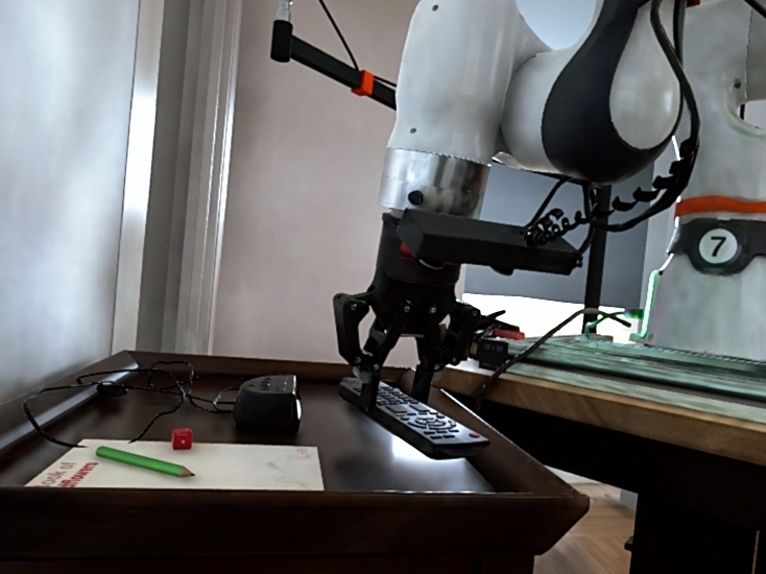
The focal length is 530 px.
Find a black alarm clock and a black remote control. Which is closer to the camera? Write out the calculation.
Black alarm clock: at (281, 397), depth ≈ 51.1 cm
Black remote control: at (432, 441), depth ≈ 37.7 cm
Comparison: 37.7 < 51.1
Answer: black remote control
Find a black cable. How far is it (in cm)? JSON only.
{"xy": [110, 390], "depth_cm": 57.2}
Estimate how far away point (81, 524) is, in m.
0.292
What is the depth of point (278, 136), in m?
1.801
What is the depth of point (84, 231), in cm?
65.9
